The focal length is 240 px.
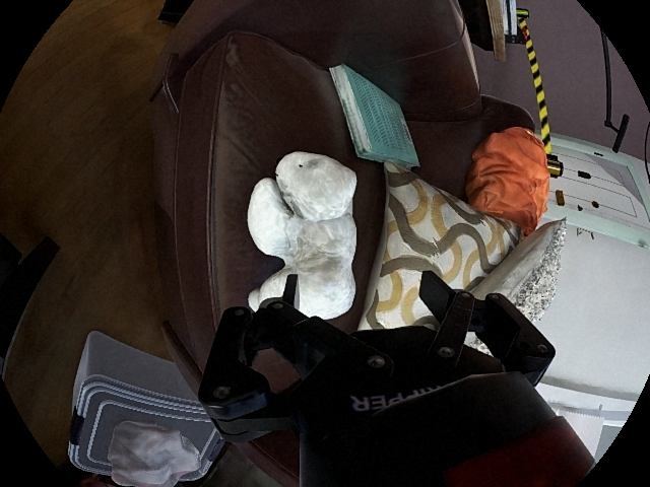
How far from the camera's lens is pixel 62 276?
0.34 m

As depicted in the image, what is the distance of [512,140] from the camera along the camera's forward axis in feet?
1.46

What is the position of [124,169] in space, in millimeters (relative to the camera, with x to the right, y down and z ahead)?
(-498, -183, 434)

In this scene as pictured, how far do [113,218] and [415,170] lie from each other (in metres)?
0.81

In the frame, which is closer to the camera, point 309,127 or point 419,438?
point 419,438

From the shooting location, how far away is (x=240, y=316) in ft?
0.33

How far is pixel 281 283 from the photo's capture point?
21.3cm

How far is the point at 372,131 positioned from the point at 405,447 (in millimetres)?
348

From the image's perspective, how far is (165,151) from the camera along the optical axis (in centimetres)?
37.4

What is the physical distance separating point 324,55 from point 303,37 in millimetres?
53

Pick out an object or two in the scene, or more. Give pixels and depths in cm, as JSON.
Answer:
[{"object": "white teddy bear", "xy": [296, 211], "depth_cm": 20.6}, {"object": "teal book", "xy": [366, 122], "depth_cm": 30.4}]

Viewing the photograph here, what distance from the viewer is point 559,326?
670mm

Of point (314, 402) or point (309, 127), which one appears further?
point (309, 127)

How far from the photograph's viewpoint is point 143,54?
1.179ft

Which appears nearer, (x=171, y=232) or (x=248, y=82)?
(x=248, y=82)

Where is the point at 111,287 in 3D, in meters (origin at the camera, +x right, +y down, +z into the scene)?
(-0.565, 0.117, 0.454)

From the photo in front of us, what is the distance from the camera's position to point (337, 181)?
0.607ft

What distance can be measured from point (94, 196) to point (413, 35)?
0.71 meters
